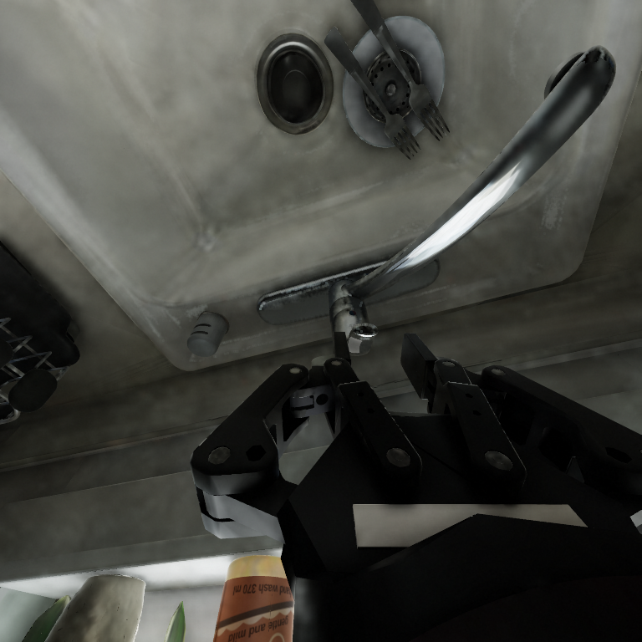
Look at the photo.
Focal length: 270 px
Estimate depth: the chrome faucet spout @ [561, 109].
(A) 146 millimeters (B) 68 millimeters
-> A
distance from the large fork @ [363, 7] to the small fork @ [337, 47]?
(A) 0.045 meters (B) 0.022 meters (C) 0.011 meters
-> A
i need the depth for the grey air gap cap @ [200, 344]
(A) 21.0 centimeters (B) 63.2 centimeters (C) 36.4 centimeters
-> C
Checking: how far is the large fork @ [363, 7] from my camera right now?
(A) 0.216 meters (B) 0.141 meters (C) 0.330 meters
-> C
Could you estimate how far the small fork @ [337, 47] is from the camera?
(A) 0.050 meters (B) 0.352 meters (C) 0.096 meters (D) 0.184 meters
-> B
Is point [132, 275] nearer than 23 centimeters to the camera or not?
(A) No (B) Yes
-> A
